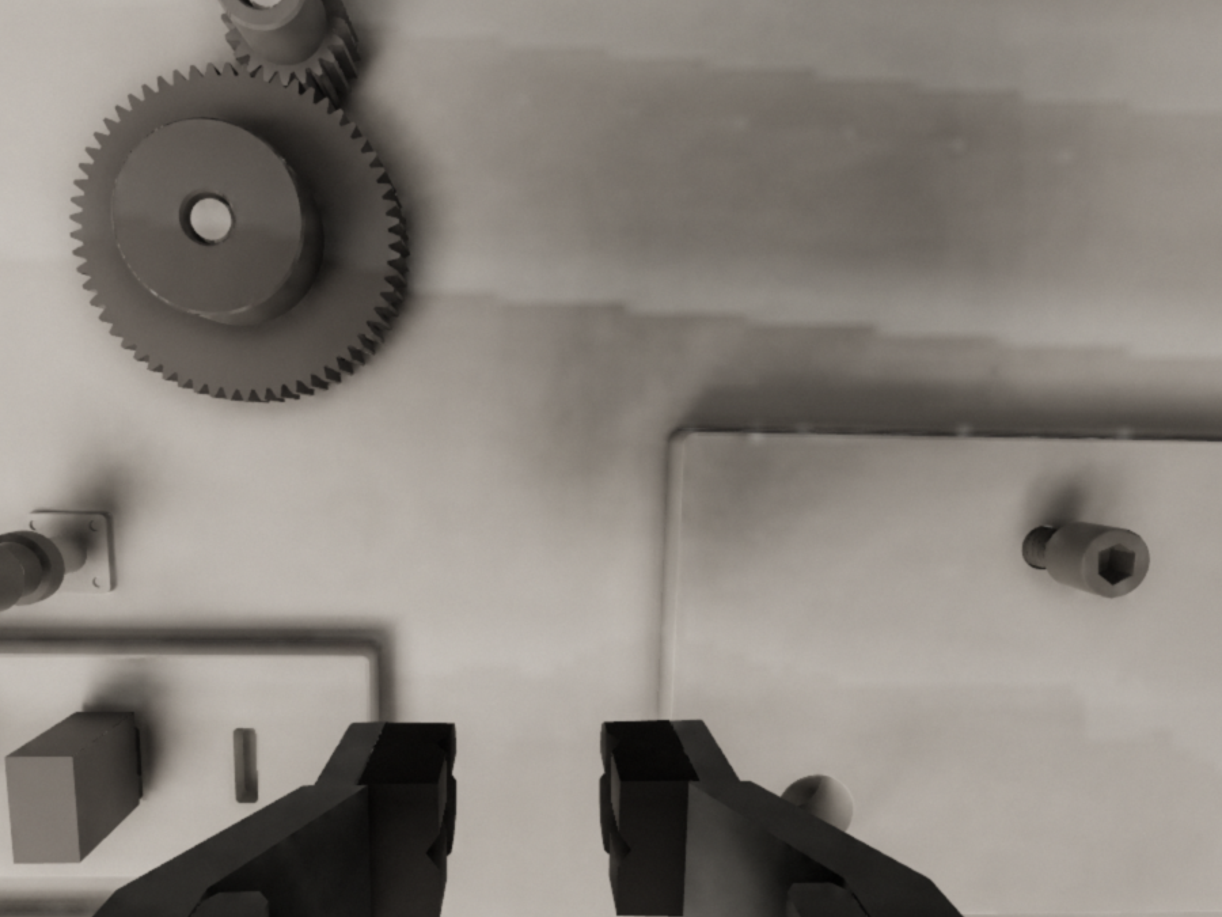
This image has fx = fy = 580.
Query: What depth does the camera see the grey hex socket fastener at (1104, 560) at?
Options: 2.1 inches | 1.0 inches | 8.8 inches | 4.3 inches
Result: 4.3 inches
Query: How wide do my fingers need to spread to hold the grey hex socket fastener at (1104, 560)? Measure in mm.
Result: 13 millimetres.
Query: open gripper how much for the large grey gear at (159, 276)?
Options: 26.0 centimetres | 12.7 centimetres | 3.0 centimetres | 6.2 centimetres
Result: 6.2 centimetres
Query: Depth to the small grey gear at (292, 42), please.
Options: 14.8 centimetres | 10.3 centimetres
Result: 10.3 centimetres
